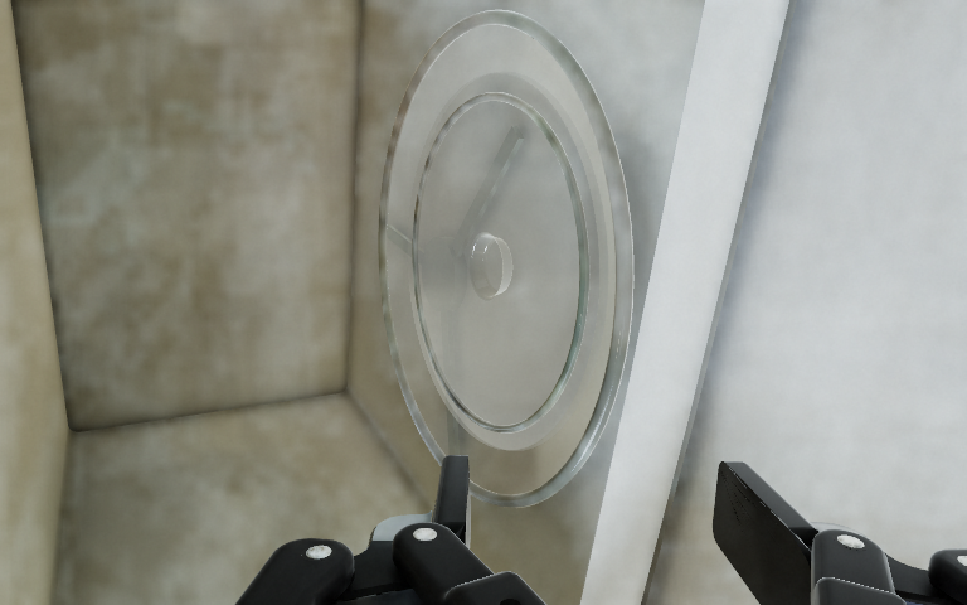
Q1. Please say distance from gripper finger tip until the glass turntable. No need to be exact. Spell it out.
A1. Sixteen centimetres

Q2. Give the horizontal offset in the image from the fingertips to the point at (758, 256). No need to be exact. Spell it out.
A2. Right: eight centimetres

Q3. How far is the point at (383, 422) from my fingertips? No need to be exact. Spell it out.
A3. Thirty-four centimetres

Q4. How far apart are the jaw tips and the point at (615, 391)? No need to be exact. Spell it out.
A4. Six centimetres

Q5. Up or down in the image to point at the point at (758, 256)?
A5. Up

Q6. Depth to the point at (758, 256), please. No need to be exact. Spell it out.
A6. Twenty-five centimetres

